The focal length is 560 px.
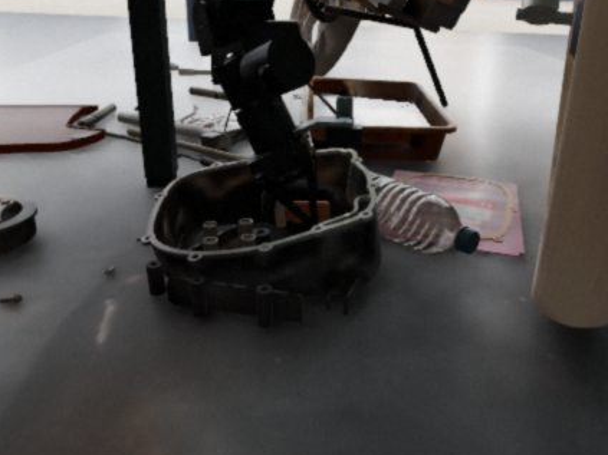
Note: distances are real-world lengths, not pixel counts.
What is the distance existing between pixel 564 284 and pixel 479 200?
0.488 meters

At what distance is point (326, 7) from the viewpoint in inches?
43.98

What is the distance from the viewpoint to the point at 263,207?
0.740 metres

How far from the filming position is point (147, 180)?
2.984 feet

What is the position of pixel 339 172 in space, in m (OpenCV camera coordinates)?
(0.048, -0.072, 0.735)

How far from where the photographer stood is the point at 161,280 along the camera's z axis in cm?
62.0

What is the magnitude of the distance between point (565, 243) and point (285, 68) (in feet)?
1.069

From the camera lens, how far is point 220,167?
0.741m

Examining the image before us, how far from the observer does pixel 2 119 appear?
1203mm

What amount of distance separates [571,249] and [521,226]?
0.446m

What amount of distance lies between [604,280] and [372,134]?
0.683m

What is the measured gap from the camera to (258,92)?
0.593 m

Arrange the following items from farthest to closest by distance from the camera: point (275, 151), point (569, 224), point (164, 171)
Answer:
point (164, 171) → point (275, 151) → point (569, 224)

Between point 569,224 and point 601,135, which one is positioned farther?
point 569,224

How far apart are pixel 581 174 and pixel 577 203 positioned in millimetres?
21

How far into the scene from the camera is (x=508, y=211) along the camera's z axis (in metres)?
0.818

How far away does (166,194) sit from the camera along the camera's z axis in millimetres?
692

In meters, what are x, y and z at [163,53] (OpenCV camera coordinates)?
(-0.201, -0.252, 0.823)

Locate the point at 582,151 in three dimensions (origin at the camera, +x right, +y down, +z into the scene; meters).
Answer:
(0.162, -0.044, 0.307)

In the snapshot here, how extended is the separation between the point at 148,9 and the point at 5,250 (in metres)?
0.364

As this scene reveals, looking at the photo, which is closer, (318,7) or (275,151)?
(275,151)

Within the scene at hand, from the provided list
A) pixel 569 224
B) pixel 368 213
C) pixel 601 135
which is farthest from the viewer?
pixel 368 213
